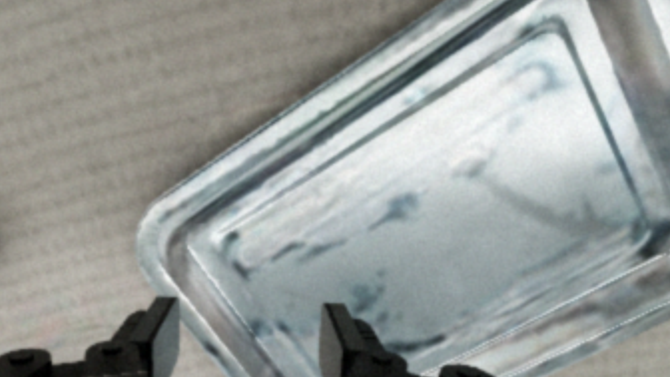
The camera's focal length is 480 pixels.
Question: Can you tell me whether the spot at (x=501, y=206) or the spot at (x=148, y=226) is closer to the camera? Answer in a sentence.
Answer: In this photo, of the spot at (x=501, y=206) and the spot at (x=148, y=226), the one closer to the camera is the spot at (x=148, y=226).

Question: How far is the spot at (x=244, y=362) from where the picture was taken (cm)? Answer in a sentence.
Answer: The estimated depth of the spot at (x=244, y=362) from the camera is 24.3cm.

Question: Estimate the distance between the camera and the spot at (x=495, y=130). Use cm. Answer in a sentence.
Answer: The spot at (x=495, y=130) has a depth from the camera of 24.1cm.

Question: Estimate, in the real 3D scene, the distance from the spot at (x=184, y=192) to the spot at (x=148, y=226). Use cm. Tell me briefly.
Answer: Straight-line distance, the spot at (x=184, y=192) to the spot at (x=148, y=226): 2.5cm.

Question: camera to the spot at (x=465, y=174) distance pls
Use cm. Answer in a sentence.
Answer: In camera coordinates, the spot at (x=465, y=174) has a depth of 24.5cm.

